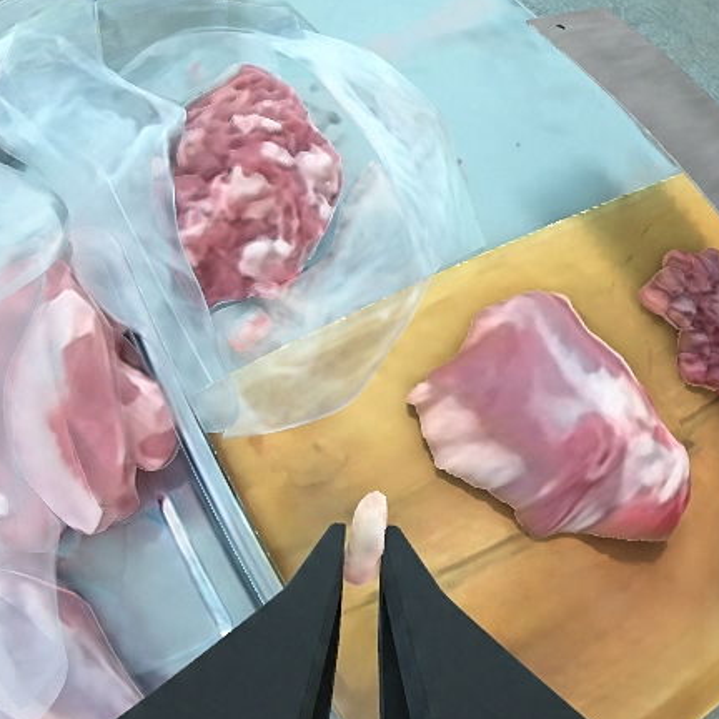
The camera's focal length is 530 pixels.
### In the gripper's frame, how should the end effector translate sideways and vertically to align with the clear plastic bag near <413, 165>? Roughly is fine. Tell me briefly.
You'd move 2 centimetres right and 7 centimetres up.

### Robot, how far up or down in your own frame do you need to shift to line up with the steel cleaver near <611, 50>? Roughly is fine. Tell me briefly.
Approximately 16 centimetres up.

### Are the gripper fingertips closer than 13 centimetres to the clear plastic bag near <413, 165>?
no

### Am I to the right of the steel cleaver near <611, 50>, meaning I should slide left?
no

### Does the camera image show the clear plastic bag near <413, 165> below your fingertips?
No.

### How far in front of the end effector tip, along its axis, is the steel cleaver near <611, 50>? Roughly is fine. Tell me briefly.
24 centimetres along the approach axis.

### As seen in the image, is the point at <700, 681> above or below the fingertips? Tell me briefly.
The point at <700, 681> appears below the fingertips in the image.

